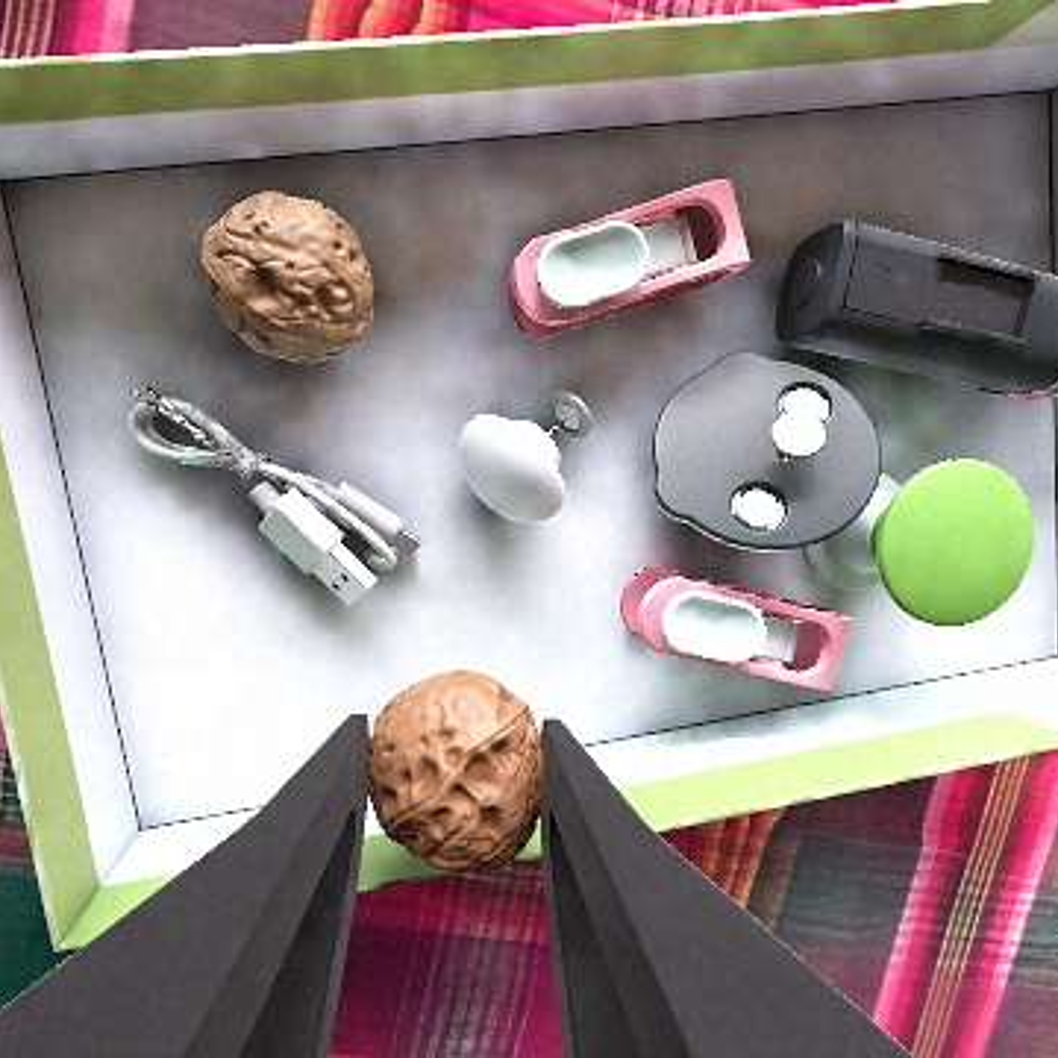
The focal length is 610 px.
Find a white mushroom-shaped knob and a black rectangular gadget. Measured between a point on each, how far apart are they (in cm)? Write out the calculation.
White mushroom-shaped knob: pixel (518, 454), depth ≈ 12.0 cm
Black rectangular gadget: pixel (980, 315), depth ≈ 13.2 cm
Gap across the image ≈ 10.6 cm
Depth gap = 13.2 - 12.0 = 1.2 cm
Total distance = √(gap across the image² + depth gap²) = √(10.6² + 1.2²) = 10.7 cm
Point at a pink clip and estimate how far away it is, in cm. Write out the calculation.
Position in the image: (592, 274)
Edges: (508, 299), (740, 223)
Size in pixels = √((740 - 508)² + (299 - 223)²) = 244 px
True size ≈ 5.1 cm
Distance = focal length · true size / size in pixels = 610 · 5.1 / 244 = 12.8 cm
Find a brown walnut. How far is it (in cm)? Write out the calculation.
Position in the image: (459, 771)
Edges: (367, 769), (542, 769)
Size in pixels = 542 - 367 = 175 px
True size ≈ 2.9 cm
Distance = focal length · true size / size in pixels = 610 · 2.9 / 175 = 10.1 cm
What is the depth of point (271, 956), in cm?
5.8
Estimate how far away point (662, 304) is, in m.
0.146
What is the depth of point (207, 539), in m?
0.140
